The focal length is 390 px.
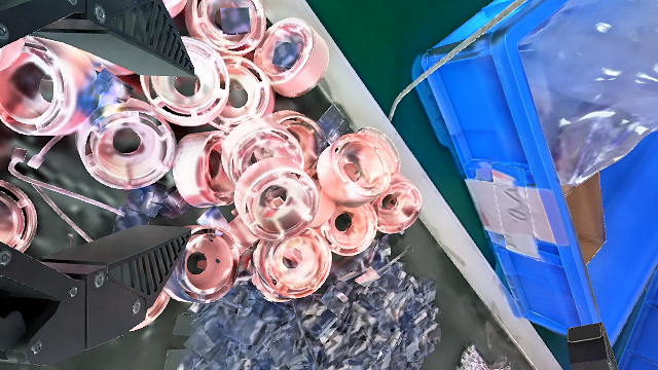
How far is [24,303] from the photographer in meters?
0.108

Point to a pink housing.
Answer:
(277, 225)

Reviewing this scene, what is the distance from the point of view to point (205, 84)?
0.895ft

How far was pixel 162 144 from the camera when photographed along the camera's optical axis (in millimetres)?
257

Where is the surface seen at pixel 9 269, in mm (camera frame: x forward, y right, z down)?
(90, -74, 20)

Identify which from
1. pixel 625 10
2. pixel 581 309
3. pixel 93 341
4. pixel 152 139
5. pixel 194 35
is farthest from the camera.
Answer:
pixel 581 309

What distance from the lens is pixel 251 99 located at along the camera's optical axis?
11.79 inches

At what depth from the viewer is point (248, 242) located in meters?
0.295

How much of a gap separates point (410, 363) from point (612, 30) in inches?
15.72

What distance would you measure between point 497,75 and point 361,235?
19.4 cm

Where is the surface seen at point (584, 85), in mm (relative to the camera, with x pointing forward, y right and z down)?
(377, 247, -96)

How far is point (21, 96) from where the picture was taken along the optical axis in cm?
23.6

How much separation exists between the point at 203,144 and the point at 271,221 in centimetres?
7.2

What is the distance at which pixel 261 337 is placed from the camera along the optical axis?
32.8cm

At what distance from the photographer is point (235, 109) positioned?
0.986 ft

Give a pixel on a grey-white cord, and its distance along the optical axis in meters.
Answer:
[451,54], 0.278 meters

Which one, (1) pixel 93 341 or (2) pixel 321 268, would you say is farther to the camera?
(2) pixel 321 268

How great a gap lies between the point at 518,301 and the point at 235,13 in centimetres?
51.3
